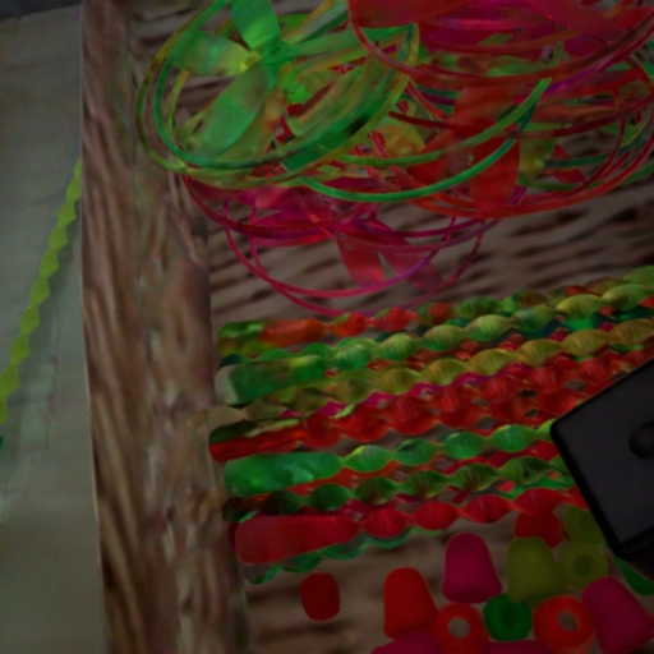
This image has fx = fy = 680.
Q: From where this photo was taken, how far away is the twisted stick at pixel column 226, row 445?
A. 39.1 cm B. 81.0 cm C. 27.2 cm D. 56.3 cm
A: C.
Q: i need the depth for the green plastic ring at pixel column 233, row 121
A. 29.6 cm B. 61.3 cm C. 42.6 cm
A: A.
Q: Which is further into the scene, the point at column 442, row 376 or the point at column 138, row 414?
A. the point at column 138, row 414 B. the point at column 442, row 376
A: B.
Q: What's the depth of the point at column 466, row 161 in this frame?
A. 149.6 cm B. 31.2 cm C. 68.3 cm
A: B.
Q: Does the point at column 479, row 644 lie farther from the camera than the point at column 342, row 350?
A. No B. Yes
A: A.
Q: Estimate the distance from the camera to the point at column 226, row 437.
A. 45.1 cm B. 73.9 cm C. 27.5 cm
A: C.
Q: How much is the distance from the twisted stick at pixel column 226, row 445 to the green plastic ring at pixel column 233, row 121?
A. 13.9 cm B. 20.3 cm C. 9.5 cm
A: A.
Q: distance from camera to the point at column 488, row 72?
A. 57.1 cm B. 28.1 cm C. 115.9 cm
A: B.
